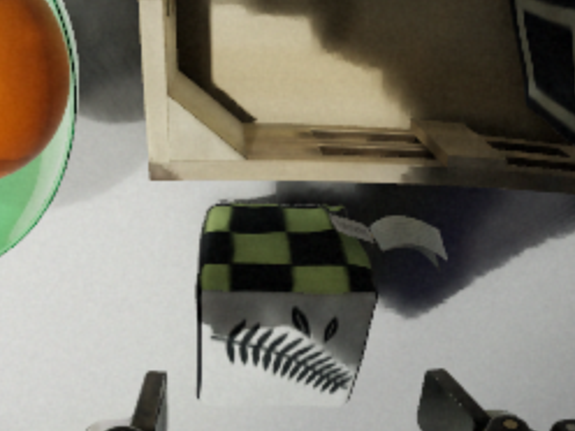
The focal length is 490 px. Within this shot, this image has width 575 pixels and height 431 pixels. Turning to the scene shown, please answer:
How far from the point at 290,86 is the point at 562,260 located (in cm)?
22.6

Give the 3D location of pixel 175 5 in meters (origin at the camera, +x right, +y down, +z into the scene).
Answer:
(-0.047, -0.095, 0.204)

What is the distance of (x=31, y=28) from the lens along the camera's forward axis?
114mm

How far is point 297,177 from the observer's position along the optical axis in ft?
0.66

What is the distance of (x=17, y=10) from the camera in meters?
0.11

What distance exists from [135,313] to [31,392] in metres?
0.12

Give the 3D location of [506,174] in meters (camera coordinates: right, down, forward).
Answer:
(0.100, -0.020, 0.211)

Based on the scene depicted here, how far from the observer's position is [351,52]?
0.740 ft

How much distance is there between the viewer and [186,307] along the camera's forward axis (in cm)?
29.2

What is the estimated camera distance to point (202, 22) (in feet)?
0.69

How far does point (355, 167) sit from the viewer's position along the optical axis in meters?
0.20

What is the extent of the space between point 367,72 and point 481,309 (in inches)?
7.32

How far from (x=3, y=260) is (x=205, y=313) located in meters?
0.15

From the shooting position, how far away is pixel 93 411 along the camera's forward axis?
0.33 meters

